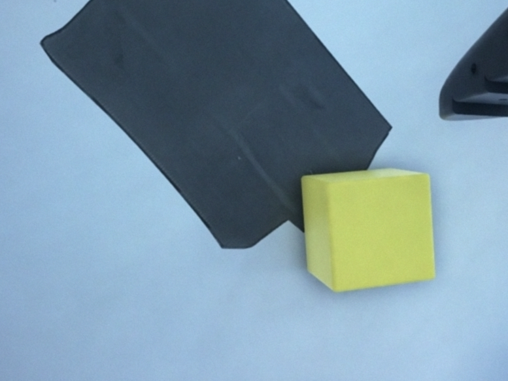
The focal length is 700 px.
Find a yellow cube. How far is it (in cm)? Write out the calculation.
Position in the image: (384, 233)
Endpoints: (364, 170), (373, 287)
Apparent size = √((373 − 364)² + (287 − 170)²) = 117 px
Actual size ≈ 2.9 cm
Distance from the camera = focal length × actual size ÷ apparent size = 700 × 2.9 ÷ 117 = 17.4 cm
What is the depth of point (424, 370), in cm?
19.1
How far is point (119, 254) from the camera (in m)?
0.17
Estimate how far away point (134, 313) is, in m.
0.17
